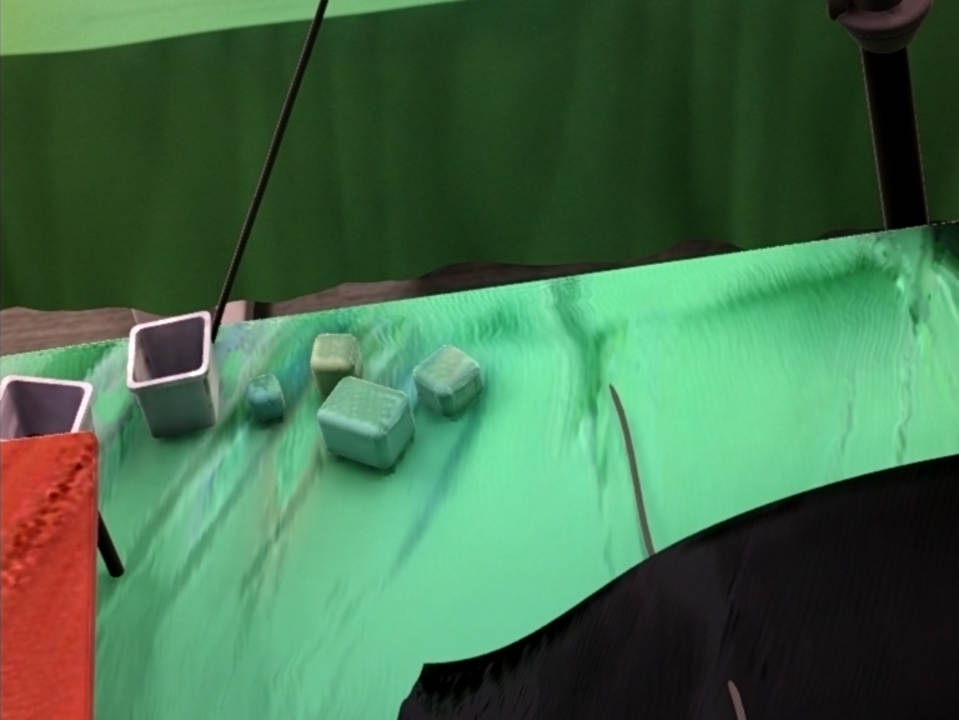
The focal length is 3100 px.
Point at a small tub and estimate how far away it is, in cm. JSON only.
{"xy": [177, 370], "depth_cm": 171.9}
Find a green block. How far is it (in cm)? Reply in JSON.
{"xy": [359, 415], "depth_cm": 163.9}
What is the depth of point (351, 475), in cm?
165.8
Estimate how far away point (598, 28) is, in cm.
206.5
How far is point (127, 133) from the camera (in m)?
2.137
